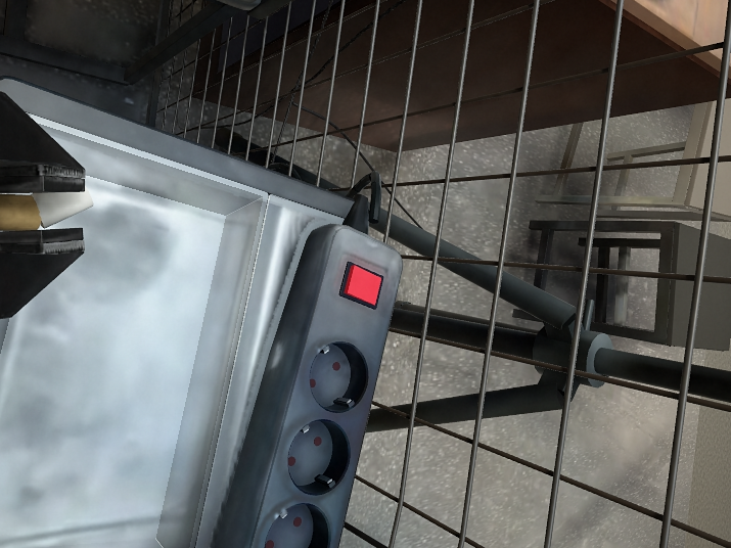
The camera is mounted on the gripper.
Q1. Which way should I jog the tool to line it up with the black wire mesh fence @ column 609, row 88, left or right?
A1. right

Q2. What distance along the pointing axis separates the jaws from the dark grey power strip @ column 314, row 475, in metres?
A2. 0.163 m

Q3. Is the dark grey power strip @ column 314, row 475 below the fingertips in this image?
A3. yes

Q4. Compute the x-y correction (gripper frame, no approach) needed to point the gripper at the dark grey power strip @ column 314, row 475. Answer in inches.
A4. 2.4 in to the right, 5.7 in down

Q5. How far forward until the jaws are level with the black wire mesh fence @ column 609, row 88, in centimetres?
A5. 17.3 cm

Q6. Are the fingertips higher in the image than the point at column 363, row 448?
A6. yes

